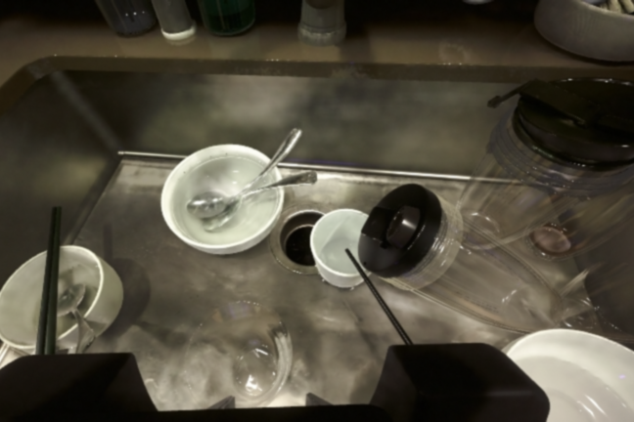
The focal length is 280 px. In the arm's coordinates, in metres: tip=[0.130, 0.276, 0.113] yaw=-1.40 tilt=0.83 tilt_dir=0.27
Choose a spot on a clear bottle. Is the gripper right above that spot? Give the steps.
Clear bottle: pixel (479, 259)
Going straight down, the gripper lands at: (291, 390)
Gap right in the image ≈ 0.174 m
Gap up in the image ≈ 0.096 m
Image right, in the arm's axes = (cos(yaw), sin(yaw)) = (cos(-1.40), sin(-1.40)) = (0.170, -0.985)
Image up, in the arm's axes = (-sin(yaw), cos(yaw)) = (0.985, 0.170)
Move = gap right × image right + gap up × image up = 0.174 × (0.170, -0.985) + 0.096 × (0.985, 0.170) = (0.124, -0.155) m
Target = tip + move = (0.130, 0.276) + (0.124, -0.155) = (0.254, 0.121) m
Distance to move = √(0.124² + (-0.155)²) = 0.198 m
Lined up (within 0.02 m)? 0.198 ≥ 0.02, so no
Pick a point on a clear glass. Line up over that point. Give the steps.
Clear glass: pixel (247, 342)
Going straight down, the gripper lands at: (291, 390)
Gap right in the image ≈ -0.048 m
Gap up in the image ≈ 0.048 m
Image right, in the arm's axes = (cos(yaw), sin(yaw)) = (cos(-1.40), sin(-1.40)) = (0.170, -0.985)
Image up, in the arm's axes = (-sin(yaw), cos(yaw)) = (0.985, 0.170)
Move = gap right × image right + gap up × image up = -0.048 × (0.170, -0.985) + 0.048 × (0.985, 0.170) = (0.039, 0.055) m
Target = tip + move = (0.130, 0.276) + (0.039, 0.055) = (0.169, 0.331) m
Distance to move = √(0.039² + 0.055²) = 0.067 m
Already lined up (within 0.02 m)? 0.067 ≥ 0.02, so no
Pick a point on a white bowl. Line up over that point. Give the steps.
White bowl: pixel (233, 213)
Going straight down, the gripper lands at: (291, 390)
Gap right in the image ≈ -0.070 m
Gap up in the image ≈ 0.205 m
Image right, in the arm's axes = (cos(yaw), sin(yaw)) = (cos(-1.40), sin(-1.40)) = (0.170, -0.985)
Image up, in the arm's axes = (-sin(yaw), cos(yaw)) = (0.985, 0.170)
Move = gap right × image right + gap up × image up = -0.070 × (0.170, -0.985) + 0.205 × (0.985, 0.170) = (0.190, 0.104) m
Target = tip + move = (0.130, 0.276) + (0.190, 0.104) = (0.320, 0.380) m
Distance to move = √(0.190² + 0.104²) = 0.217 m
Already lined up (within 0.02 m)? 0.217 ≥ 0.02, so no
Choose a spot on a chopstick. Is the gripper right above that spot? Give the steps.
Chopstick: pixel (55, 264)
Going straight down, the gripper lands at: (291, 390)
Gap right in the image ≈ -0.254 m
Gap up in the image ≈ 0.126 m
Image right, in the arm's axes = (cos(yaw), sin(yaw)) = (cos(-1.40), sin(-1.40)) = (0.170, -0.985)
Image up, in the arm's axes = (-sin(yaw), cos(yaw)) = (0.985, 0.170)
Move = gap right × image right + gap up × image up = -0.254 × (0.170, -0.985) + 0.126 × (0.985, 0.170) = (0.081, 0.272) m
Target = tip + move = (0.130, 0.276) + (0.081, 0.272) = (0.211, 0.548) m
Distance to move = √(0.081² + 0.272²) = 0.284 m
Lined up (within 0.02 m)? 0.284 ≥ 0.02, so no
